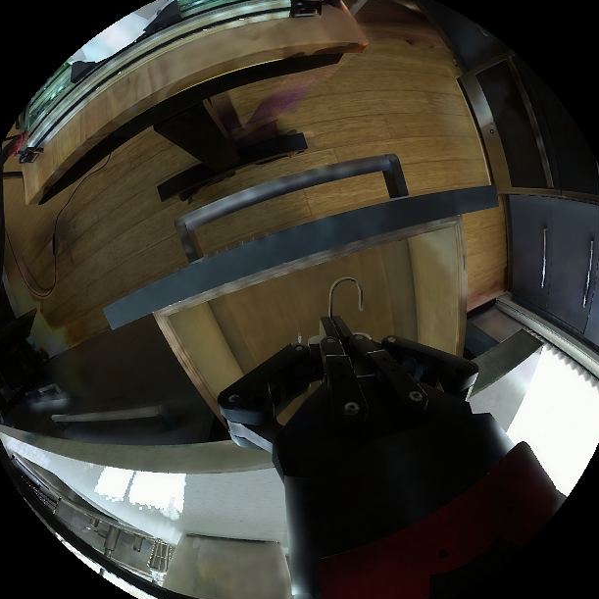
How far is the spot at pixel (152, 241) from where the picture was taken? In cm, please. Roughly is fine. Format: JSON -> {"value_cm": 91}
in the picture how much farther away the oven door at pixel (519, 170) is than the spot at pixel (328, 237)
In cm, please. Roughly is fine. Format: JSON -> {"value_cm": 52}
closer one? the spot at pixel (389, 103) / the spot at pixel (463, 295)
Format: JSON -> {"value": "spot at pixel (463, 295)"}
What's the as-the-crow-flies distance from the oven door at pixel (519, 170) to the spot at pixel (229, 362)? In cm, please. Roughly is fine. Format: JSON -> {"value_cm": 145}
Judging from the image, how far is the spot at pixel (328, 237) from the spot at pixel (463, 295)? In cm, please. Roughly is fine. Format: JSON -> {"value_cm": 15}
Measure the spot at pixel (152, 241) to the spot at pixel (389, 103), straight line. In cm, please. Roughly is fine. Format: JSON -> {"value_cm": 132}
